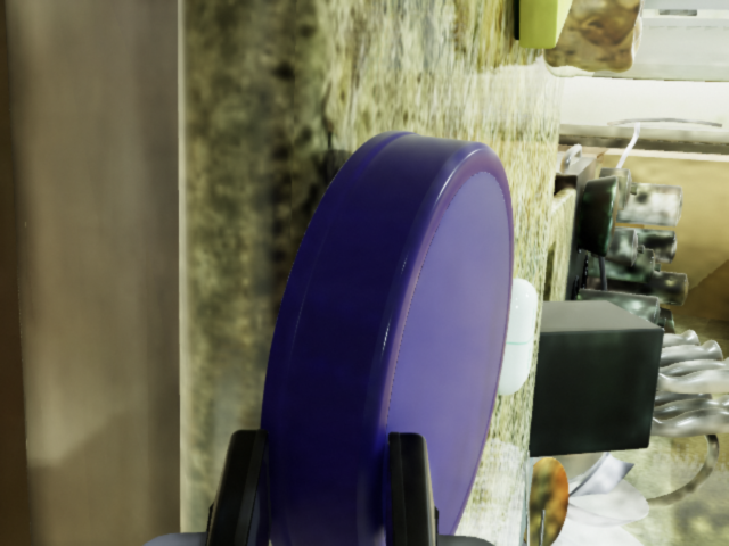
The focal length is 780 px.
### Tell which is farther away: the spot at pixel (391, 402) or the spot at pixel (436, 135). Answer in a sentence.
As for the spot at pixel (391, 402) and the spot at pixel (436, 135), the farther away is the spot at pixel (436, 135).

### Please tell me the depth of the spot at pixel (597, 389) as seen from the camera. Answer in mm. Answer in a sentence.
The spot at pixel (597, 389) appears at a camera distance of 746 mm.

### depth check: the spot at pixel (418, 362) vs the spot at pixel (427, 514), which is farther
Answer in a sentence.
Looking at the spot at pixel (418, 362) and the spot at pixel (427, 514), the one further back is the spot at pixel (418, 362).

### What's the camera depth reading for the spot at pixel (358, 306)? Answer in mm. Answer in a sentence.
The estimated depth of the spot at pixel (358, 306) from the camera is 145 mm.

